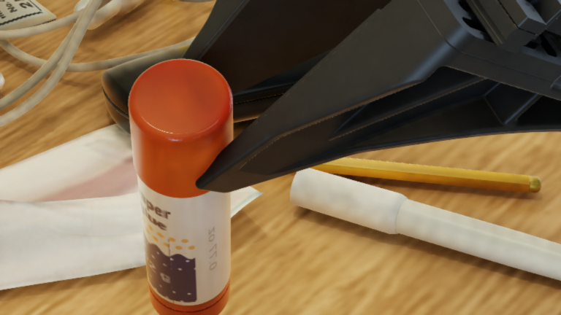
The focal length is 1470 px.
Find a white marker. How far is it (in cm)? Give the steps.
Location: (521, 257)
Edges: (476, 256), (486, 222)
Span in pixels = sqrt((486 - 476)**2 + (256 - 222)**2) = 35 px
Physical span ~ 1.4 cm
Depth = focal length * physical span / span in pixels = 1470 * 1.4 / 35 = 58.8 cm
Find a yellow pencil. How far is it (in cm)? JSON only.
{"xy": [428, 173], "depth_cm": 60.3}
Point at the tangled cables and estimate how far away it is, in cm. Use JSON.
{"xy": [44, 69], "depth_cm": 63.4}
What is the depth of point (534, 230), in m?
0.583
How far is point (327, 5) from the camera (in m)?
0.394
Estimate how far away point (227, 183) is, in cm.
38.2
